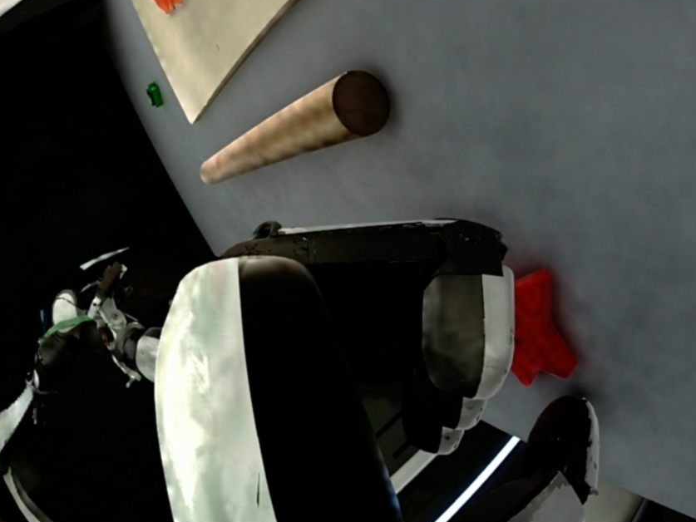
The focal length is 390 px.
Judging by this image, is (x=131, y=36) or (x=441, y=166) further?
(x=131, y=36)

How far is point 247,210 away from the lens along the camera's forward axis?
0.398m

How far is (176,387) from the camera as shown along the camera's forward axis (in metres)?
0.057

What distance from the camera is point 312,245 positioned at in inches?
3.80

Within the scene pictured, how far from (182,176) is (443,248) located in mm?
618

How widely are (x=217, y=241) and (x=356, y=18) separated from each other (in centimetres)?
60.3

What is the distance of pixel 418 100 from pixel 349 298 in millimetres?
82

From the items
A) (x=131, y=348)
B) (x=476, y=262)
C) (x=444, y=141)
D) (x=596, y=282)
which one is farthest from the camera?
(x=131, y=348)

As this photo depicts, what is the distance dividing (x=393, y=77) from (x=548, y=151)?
65 millimetres

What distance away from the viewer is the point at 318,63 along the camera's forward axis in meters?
0.164

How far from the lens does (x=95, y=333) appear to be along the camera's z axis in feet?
1.212

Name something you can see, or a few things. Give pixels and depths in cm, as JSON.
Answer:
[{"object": "wooden rolling pin", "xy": [285, 135], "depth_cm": 17.0}]

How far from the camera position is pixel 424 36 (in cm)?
11.2

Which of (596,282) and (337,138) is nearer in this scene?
(596,282)

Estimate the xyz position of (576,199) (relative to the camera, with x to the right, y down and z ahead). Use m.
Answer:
(0.069, -0.019, 0.103)

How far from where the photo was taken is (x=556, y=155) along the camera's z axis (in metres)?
0.100

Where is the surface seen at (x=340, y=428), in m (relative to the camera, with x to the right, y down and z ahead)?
(-0.001, 0.025, 0.054)

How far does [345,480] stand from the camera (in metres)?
0.048
